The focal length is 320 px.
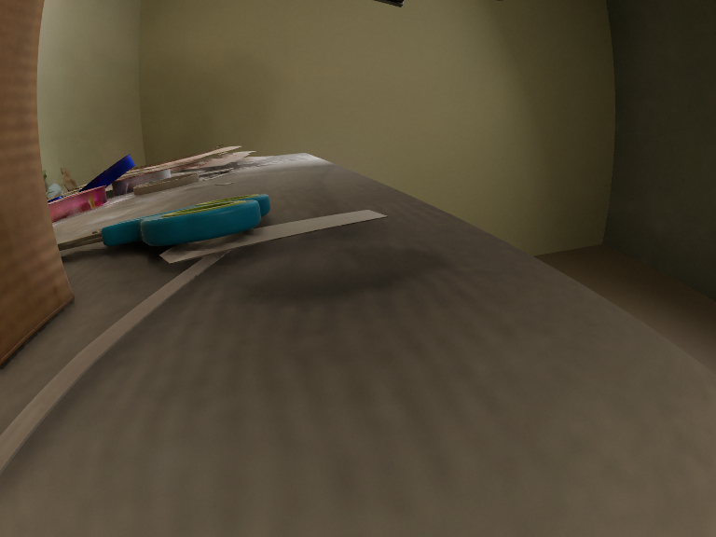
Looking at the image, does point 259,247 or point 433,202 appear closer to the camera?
point 259,247

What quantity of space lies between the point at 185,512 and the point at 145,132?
167.1 cm

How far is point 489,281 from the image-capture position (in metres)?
0.061

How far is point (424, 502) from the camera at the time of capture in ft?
0.072

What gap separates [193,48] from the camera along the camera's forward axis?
110.0cm

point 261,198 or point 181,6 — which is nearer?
point 261,198

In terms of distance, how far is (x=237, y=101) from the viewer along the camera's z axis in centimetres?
126.1

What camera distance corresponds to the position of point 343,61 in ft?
4.277

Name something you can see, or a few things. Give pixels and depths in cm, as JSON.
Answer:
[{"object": "white paper strip", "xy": [187, 253], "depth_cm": 7.1}, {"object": "narrow strip", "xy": [83, 359], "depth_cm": 3.5}, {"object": "pink ribbon spool", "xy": [81, 204], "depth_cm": 22.4}, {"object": "blue ribbon spool", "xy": [117, 171], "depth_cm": 30.1}, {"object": "thin beige ring", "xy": [167, 185], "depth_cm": 27.7}]

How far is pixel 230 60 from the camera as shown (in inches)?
46.23

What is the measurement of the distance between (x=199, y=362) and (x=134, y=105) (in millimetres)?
1619

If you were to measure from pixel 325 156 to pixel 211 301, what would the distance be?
4.963 feet

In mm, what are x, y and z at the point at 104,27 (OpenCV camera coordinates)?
(-957, -911, 686)

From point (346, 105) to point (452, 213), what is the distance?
2.718 ft

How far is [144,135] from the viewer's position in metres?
1.193

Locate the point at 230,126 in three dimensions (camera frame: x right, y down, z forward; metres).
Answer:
(-0.587, -0.656, 1.298)

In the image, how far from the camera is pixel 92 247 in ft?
0.342
